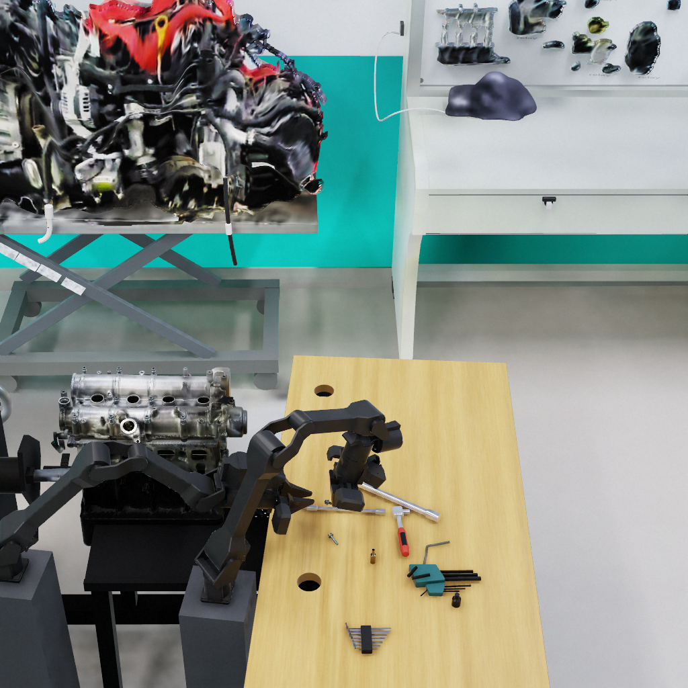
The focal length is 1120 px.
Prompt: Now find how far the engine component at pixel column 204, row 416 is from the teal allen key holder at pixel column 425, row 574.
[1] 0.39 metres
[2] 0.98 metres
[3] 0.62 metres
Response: [3] 0.62 metres

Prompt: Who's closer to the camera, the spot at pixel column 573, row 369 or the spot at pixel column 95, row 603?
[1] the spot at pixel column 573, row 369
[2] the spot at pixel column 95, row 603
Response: [2] the spot at pixel column 95, row 603

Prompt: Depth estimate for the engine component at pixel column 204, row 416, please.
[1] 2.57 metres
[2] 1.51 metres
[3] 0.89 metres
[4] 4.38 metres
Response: [1] 2.57 metres

